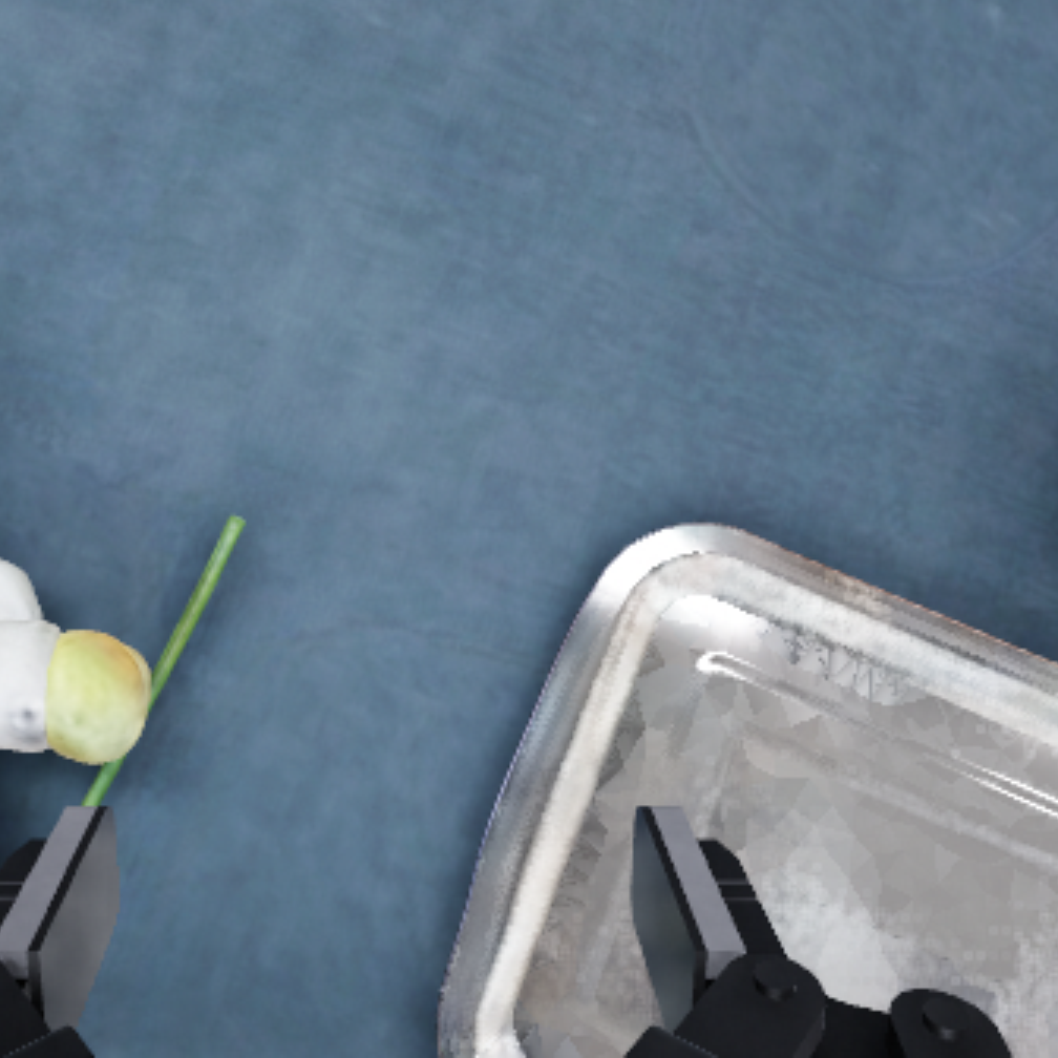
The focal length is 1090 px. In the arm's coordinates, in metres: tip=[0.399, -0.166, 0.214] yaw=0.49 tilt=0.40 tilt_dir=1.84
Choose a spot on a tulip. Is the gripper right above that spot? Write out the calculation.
Tulip: pixel (193, 609)
Where the gripper would land: (344, 740)
Error right in the picture: about -0.043 m
Error up in the picture: about 0.038 m
Picture right, in the arm's axes = (cos(yaw), sin(yaw)) = (cos(0.49), sin(0.49)) = (0.882, 0.471)
Picture up, in the arm's axes = (-sin(yaw), cos(yaw)) = (-0.471, 0.882)
Move = error right * picture right + error up * picture up = -0.043 * (0.882, 0.471) + 0.038 * (-0.471, 0.882) = (-0.056, 0.013) m
Target = tip + move = (0.399, -0.166) + (-0.056, 0.013) = (0.343, -0.153) m
Distance to move = sqrt((-0.056)^2 + 0.013^2) = 0.057 m
Lined up (within 0.02 m)? 0.057 >= 0.02, so no
